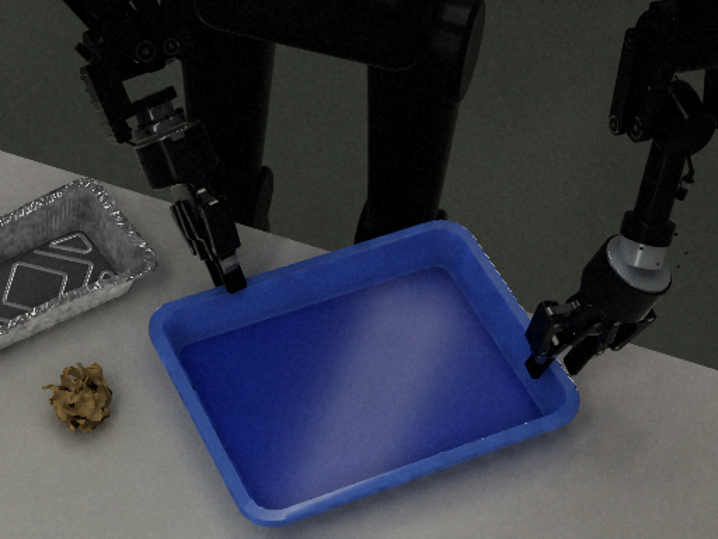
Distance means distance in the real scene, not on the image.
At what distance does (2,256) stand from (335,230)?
45.42 inches

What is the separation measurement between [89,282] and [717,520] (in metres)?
0.691

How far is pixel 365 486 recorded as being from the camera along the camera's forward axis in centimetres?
182.0

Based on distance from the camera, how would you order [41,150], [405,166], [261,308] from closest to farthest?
[261,308] < [405,166] < [41,150]

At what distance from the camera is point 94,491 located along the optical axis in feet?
6.075

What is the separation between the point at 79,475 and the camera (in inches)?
73.37

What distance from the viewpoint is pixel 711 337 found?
303.7cm

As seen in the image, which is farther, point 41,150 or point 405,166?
point 41,150

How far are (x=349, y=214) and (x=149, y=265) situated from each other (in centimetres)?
119.9

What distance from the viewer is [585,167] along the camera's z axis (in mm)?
3272

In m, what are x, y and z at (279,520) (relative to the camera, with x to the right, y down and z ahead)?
(-0.074, 0.233, 1.789)

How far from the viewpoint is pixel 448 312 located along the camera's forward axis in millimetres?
2028

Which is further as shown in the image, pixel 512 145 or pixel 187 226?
pixel 512 145

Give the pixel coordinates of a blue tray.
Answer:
[264,400]

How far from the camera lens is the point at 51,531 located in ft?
5.968

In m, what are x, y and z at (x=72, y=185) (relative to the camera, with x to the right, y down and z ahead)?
(-0.307, -0.089, 2.056)

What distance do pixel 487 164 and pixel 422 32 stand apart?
1.200 metres

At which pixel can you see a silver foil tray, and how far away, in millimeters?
(79, 235), 2069 millimeters

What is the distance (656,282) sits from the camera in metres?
1.818

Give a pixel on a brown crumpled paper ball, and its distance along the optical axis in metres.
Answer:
[90, 392], 1.873 metres
